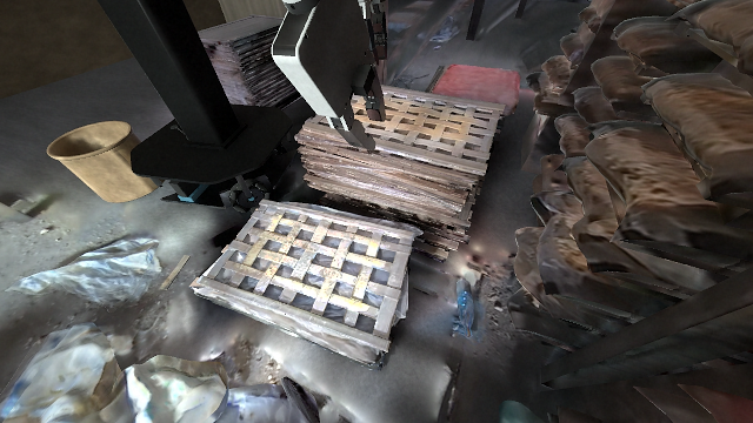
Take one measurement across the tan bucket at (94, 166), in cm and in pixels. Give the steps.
True size ≈ 35.1 cm
Edges: (86, 125), (116, 203)
Apparent size = √((116 − 86)² + (203 − 125)²) = 84 px
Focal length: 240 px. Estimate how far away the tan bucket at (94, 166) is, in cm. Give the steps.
Distance from the camera = focal length × true size / apparent size = 240 × 35.1 / 84 = 100.3 cm
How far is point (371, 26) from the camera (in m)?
0.717
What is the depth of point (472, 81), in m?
1.192
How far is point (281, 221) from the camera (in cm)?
79.5
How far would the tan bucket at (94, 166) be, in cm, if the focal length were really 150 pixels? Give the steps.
Distance from the camera = focal length × true size / apparent size = 150 × 35.1 / 84 = 62.7 cm
